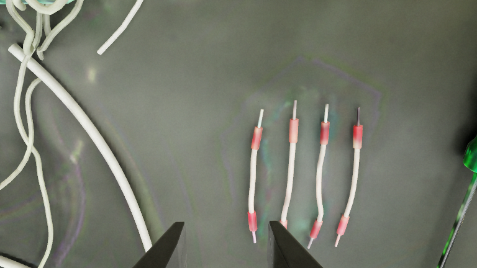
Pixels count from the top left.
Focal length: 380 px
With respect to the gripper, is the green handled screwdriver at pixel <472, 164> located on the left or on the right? Relative to the end effector, the green handled screwdriver at pixel <472, 164> falls on the right.
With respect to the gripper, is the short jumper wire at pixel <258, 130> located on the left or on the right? Relative to the end effector, the short jumper wire at pixel <258, 130> falls on the right.
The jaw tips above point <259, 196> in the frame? No.
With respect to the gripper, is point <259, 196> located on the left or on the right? Relative to the end effector, point <259, 196> falls on the right.
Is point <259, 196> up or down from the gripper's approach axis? In the tool frame, the vertical direction toward point <259, 196> is down.
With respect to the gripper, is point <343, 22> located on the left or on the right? Relative to the end effector, point <343, 22> falls on the right.
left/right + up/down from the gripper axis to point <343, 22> The alignment correction needed for point <343, 22> in the gripper's frame is 4.8 cm to the right and 5.2 cm up.
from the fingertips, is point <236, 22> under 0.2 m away Yes.
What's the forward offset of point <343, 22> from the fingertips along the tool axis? Along the gripper's pointing direction, point <343, 22> lies ahead of the fingertips by 6.6 cm.
